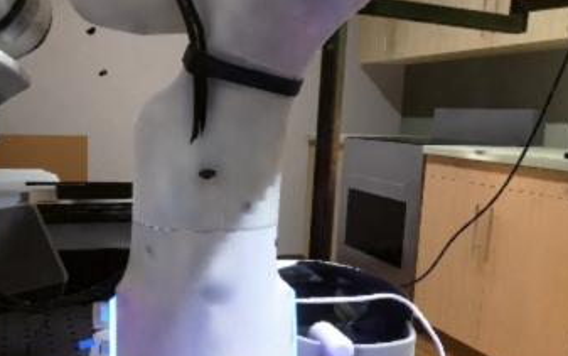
camera depth of the point at (201, 125): 421 millimetres
camera depth of the point at (521, 0): 1014 millimetres
camera depth of the point at (243, 24): 405 millimetres
